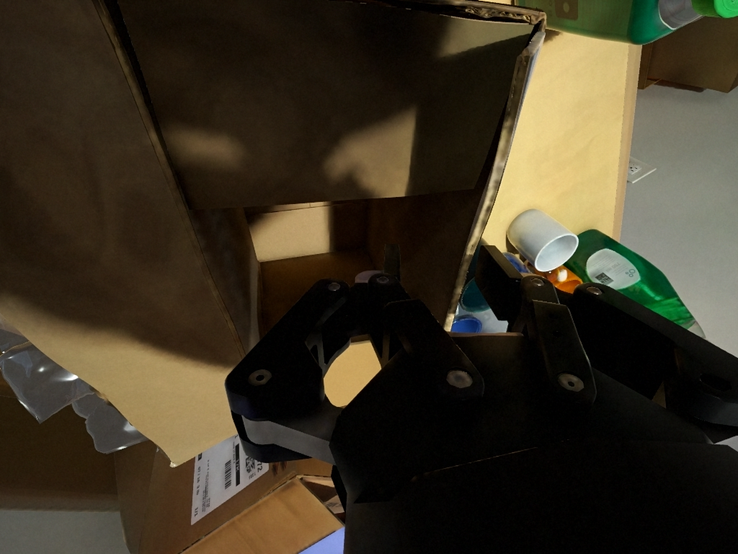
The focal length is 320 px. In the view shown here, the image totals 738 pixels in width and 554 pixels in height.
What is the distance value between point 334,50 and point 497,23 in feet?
0.231

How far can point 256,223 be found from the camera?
0.423 metres

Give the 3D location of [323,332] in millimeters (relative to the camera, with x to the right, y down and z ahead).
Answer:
(-19, 22, 132)

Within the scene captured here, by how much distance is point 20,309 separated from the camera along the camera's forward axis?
0.148 meters

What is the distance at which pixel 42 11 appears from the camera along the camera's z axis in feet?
0.321

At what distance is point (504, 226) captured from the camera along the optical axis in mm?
572

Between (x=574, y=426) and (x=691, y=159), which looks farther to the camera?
(x=691, y=159)

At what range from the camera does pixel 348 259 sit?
0.481 metres

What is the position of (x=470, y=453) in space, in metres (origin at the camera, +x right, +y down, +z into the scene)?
(0.020, 0.035, 0.065)

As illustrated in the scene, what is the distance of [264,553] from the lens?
38.0 centimetres

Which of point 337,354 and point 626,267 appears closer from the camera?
point 337,354

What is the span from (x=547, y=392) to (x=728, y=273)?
1.062 metres

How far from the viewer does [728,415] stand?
0.077 meters

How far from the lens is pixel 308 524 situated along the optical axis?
36.3cm

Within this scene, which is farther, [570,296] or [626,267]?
[626,267]

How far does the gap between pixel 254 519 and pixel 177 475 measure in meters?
0.191

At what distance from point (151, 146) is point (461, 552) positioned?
15.7 cm
